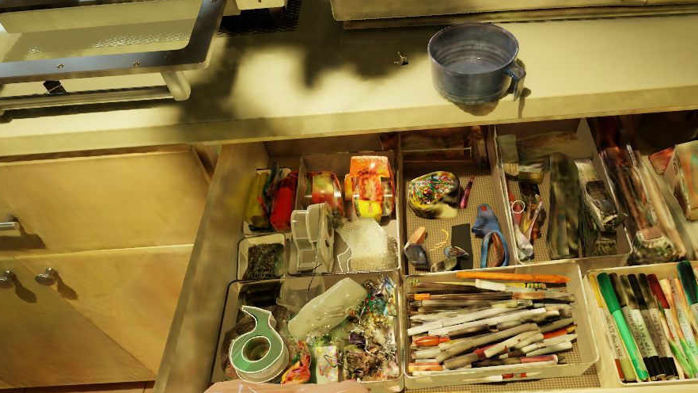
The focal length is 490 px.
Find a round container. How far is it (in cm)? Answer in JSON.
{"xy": [479, 68], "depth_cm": 63.2}
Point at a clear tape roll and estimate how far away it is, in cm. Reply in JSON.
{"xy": [299, 216], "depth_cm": 67.6}
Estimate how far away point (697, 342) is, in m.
0.581
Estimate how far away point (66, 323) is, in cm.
102.3
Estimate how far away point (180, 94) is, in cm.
60.8
